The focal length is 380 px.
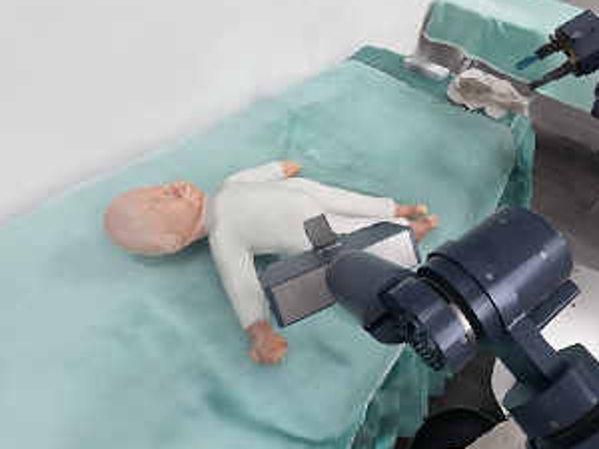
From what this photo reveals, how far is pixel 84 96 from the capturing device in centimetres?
72.0

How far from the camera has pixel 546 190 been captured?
1.80 metres

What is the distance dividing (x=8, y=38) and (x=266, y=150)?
41.8cm

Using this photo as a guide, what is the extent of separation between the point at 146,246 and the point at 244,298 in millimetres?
164

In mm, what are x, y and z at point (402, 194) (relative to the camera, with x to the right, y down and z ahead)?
(232, -62, 758)

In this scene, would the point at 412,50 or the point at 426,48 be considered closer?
the point at 412,50

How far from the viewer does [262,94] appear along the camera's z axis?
1057mm

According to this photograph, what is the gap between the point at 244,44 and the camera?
92.3 centimetres

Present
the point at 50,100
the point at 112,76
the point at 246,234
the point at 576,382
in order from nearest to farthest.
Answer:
1. the point at 576,382
2. the point at 246,234
3. the point at 50,100
4. the point at 112,76

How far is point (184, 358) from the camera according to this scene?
1.724 ft

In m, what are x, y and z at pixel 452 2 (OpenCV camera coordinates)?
(0.698, -0.967, 1.534)

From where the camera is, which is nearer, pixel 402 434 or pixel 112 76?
pixel 112 76

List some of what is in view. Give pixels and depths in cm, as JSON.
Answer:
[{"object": "crumpled baby garment", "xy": [496, 90], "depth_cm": 101.9}]

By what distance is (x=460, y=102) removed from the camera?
1.02 metres

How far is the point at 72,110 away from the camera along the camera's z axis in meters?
0.72

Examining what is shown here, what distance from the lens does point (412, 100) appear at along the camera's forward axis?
1.04m

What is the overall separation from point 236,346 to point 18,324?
274 millimetres

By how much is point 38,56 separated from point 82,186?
225 millimetres
